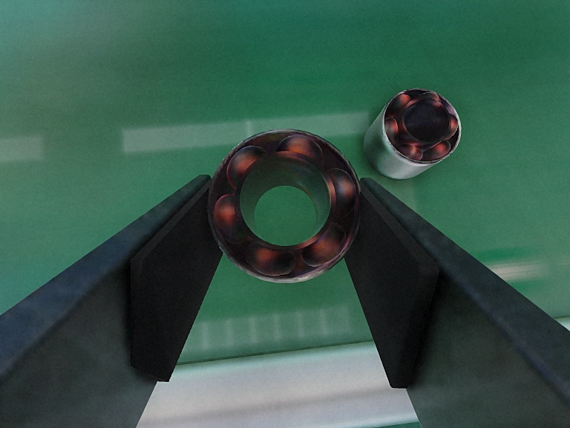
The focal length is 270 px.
To pick up the stator at pixel [340, 204], how wide is it across? Measure in centimetres.
4.5 cm
What's the camera's distance to the stator at pixel [340, 204]? Measure in centimetres.
It's 7.8 cm away.
